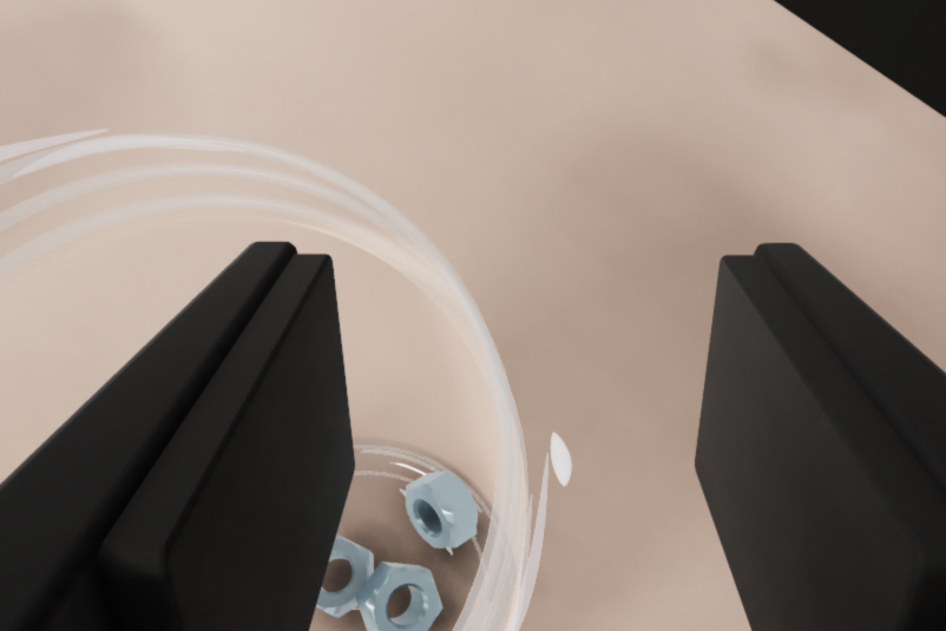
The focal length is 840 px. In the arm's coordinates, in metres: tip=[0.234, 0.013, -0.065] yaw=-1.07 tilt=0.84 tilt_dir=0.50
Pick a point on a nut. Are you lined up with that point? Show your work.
Nut: pixel (429, 510)
Where the gripper would land if it went straight down: (522, 442)
Gap right in the picture ≈ -0.021 m
Gap up in the picture ≈ 0.015 m, after correcting for the viewing angle (in raw pixels, the point is below the landing spot)
Picture right, in the arm's axes = (cos(yaw), sin(yaw)) = (cos(-1.07), sin(-1.07)) = (0.480, -0.877)
Picture up, in the arm's axes = (-sin(yaw), cos(yaw)) = (0.877, 0.480)
Move = gap right × picture right + gap up × picture up = -0.021 × (0.480, -0.877) + 0.015 × (0.877, 0.480) = (0.003, 0.026) m
Goal = tip + move = (0.234, 0.013) + (0.003, 0.026) = (0.237, 0.039) m
Length of the move = √(0.003² + 0.026²) = 0.026 m
Lined up (within 0.02 m)? 0.026 ≥ 0.02, so no
